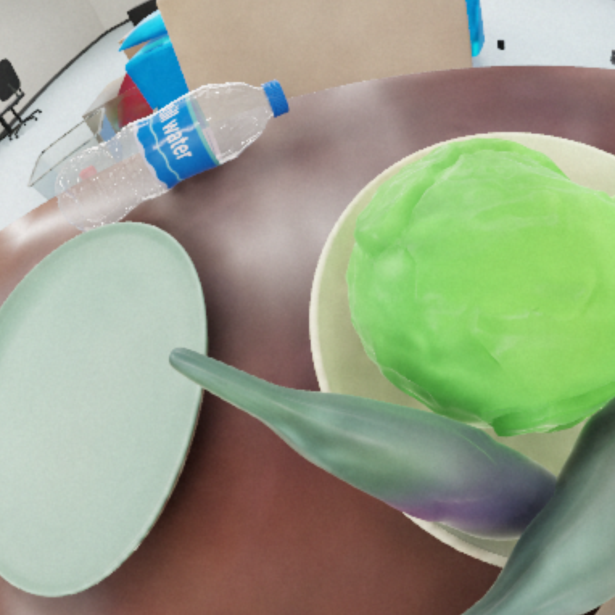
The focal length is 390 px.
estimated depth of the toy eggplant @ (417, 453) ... 0.063 metres
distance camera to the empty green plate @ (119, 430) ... 0.192 metres
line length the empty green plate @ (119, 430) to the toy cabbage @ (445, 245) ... 0.194 metres
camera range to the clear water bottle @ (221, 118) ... 0.253 metres
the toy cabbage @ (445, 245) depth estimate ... 0.080 metres
